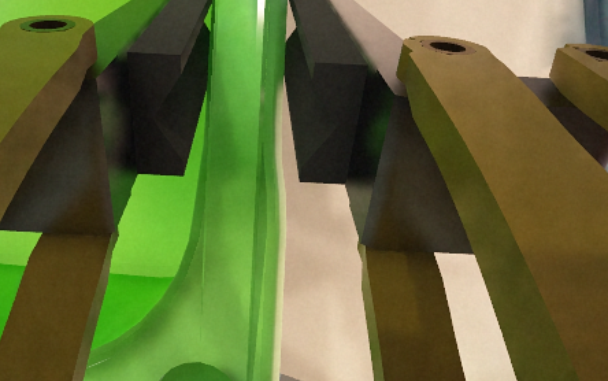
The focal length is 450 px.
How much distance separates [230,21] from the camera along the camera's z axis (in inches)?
3.62

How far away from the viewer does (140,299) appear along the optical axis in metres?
0.139

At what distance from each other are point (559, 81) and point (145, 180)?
0.456 feet

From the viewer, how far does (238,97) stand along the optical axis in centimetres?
9.2

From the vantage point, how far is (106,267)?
0.185 feet

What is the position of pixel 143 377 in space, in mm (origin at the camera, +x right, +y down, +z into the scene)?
(-34, 39, 94)

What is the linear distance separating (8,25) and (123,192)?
2.6cm

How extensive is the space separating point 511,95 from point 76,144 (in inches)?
1.81

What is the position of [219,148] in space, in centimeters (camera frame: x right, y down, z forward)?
(-1.8, -0.9, 9.3)

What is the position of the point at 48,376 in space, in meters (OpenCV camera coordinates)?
(-0.025, 0.018, 0.042)

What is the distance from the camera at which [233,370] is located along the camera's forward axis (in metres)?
0.094

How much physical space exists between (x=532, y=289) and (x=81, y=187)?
0.163 feet

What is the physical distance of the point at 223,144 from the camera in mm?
93

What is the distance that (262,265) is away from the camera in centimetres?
9.4

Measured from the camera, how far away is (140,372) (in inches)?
3.69

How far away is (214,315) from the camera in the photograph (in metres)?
0.093

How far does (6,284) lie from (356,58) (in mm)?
143

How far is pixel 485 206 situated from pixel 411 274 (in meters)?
0.035
